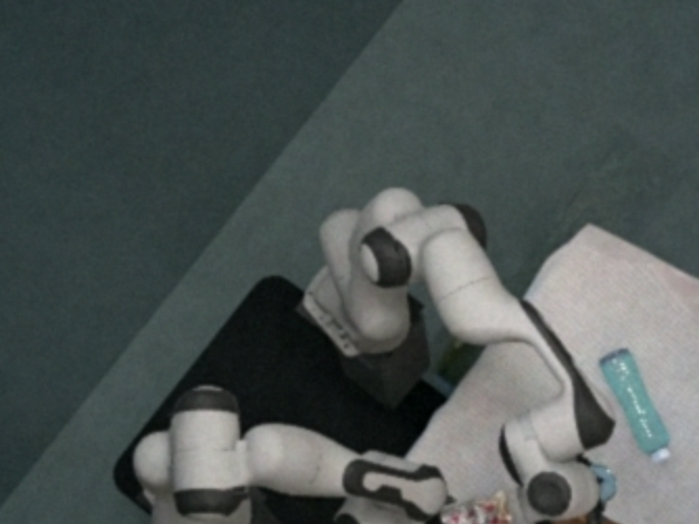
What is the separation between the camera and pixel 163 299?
429.2 centimetres

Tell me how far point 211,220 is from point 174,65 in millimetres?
436

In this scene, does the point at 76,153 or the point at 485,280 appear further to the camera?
the point at 76,153

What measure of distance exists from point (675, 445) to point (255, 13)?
5.754 feet

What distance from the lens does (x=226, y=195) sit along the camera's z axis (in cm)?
435.8

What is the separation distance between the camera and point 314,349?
406.1cm

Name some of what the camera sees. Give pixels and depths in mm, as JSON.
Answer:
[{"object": "light-blue water bottle", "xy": [618, 370], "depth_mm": 3347}]

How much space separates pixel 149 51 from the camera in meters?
4.487

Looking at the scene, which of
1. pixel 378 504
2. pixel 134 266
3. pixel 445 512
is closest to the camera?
pixel 378 504

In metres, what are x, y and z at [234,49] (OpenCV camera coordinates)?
(-0.298, -0.551, 4.469)

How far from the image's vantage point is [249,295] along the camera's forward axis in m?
4.110

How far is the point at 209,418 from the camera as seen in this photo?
2729 millimetres

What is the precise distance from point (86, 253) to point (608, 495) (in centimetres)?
188.3

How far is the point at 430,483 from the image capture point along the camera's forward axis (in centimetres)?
293.2

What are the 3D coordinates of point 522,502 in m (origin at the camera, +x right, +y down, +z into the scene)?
(0.278, 0.385, 2.744)

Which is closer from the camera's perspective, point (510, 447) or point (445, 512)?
point (510, 447)

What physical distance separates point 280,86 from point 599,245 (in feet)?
4.041

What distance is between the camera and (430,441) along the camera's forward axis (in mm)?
3399
